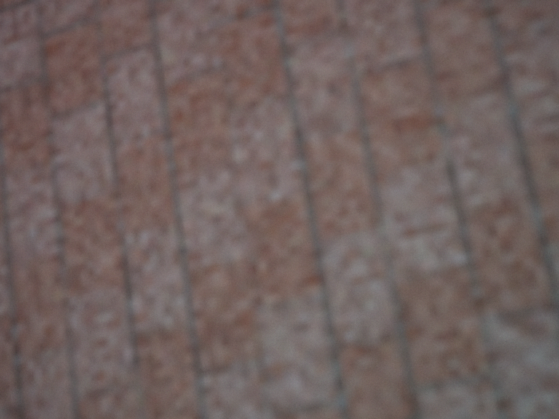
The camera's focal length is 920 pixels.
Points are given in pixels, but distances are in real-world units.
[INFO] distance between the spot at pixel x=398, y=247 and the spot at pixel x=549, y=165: 45 cm
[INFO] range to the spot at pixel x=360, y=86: 260 cm
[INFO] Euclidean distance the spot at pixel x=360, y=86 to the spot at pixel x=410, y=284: 58 cm
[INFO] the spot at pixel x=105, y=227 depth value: 280 cm
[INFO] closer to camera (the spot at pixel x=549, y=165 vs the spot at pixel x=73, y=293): The spot at pixel x=549, y=165
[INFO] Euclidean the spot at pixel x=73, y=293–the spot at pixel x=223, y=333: 51 cm
